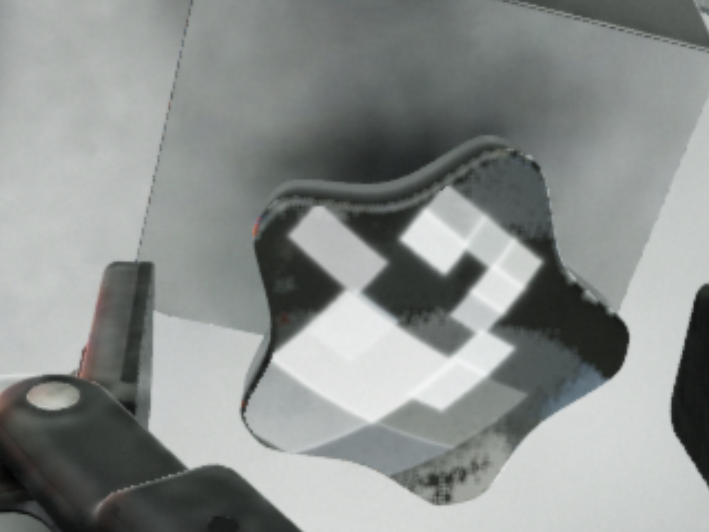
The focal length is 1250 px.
Query: how far to the surface at (685, 123) from the fingertips
Answer in centimeters. Number only.
Result: 5.3
Query: From the tips of the fingers, how far forward along the approach axis is the surface at (231, 216)? Answer in centimeters. Number only.
Result: 2.6
Query: what's the forward distance to the surface at (594, 105) from the fingertips along the gripper's pointing direction
Answer in centimeters. Number only.
Result: 2.4
Query: Should the hand be moved left or right to match up with the surface at (231, 216)?
Result: left
